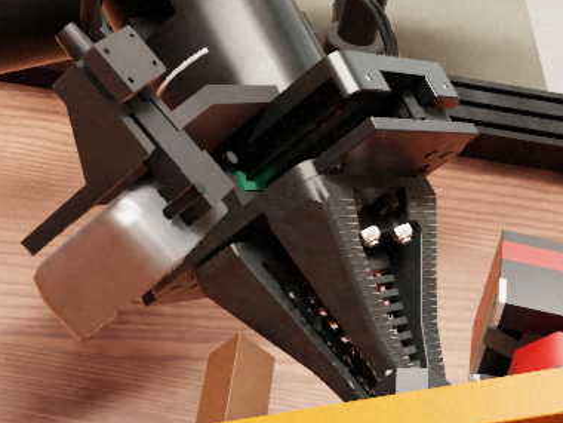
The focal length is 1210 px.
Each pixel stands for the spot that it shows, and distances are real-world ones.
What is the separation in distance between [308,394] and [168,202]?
28.2cm

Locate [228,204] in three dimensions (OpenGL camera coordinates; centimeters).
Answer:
(-1.5, 0.2, -35.1)

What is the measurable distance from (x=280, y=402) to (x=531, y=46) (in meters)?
1.901

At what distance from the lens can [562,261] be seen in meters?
0.378

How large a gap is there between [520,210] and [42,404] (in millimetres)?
312

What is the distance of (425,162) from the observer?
375 mm

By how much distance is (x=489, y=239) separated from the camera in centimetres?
68.2

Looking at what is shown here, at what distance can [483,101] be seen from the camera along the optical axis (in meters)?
0.751

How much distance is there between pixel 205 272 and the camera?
357 millimetres

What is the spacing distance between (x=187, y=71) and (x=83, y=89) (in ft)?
0.246

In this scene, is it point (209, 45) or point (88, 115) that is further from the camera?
point (209, 45)

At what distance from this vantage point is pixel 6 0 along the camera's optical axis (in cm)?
34.7

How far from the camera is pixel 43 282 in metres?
0.309

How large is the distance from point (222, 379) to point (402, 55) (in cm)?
195.7

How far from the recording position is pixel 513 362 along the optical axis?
364 mm

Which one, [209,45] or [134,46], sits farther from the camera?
[209,45]

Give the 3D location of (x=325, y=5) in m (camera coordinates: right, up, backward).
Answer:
(0.084, 0.396, -2.342)

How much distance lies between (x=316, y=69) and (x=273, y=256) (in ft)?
0.199

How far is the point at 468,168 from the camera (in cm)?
73.1

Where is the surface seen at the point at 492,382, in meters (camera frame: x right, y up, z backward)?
(0.050, -0.040, -0.287)

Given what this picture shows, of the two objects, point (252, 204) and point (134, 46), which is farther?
point (252, 204)
